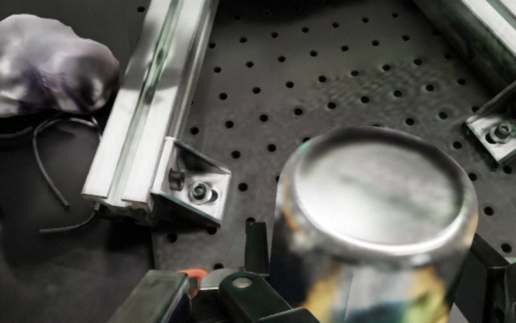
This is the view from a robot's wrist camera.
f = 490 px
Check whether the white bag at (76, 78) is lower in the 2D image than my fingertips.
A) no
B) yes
A)
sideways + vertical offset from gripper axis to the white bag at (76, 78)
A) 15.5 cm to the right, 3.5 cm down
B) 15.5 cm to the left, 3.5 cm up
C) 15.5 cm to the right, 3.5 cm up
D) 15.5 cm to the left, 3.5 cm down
B)
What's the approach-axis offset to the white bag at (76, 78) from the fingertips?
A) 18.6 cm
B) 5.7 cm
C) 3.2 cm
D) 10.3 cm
A)
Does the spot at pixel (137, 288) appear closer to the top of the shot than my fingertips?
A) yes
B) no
B)
